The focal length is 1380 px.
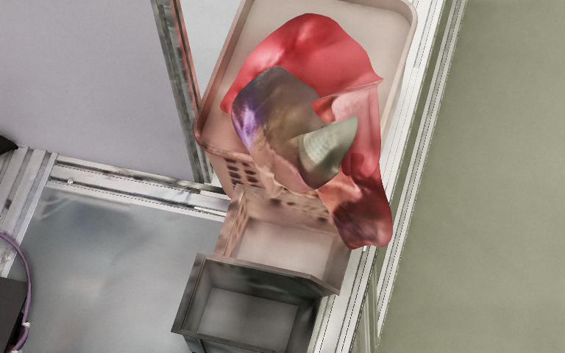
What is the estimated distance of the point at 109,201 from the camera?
6.926 feet

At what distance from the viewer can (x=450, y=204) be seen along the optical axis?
2.945 m

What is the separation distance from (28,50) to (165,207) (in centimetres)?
33.2

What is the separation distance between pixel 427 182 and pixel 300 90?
1095mm

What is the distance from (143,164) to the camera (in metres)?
2.126

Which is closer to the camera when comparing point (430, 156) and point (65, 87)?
point (65, 87)

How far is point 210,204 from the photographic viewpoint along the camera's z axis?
2098mm

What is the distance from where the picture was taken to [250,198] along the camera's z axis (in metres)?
2.025

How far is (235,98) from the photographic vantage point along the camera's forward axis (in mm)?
1967

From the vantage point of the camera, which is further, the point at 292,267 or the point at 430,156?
the point at 430,156

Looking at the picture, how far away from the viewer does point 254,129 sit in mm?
1935

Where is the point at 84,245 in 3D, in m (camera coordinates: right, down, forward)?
(-0.297, 0.103, 2.074)

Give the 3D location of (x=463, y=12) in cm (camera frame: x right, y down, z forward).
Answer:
(39.0, -35.5, 298.9)

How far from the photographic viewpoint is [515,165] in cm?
298.4

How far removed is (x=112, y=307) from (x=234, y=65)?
0.399 metres

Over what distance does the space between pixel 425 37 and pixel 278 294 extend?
53.1cm

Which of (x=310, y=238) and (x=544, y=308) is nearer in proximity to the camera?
(x=310, y=238)

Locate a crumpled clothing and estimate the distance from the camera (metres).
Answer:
[308,144], 1.866 metres
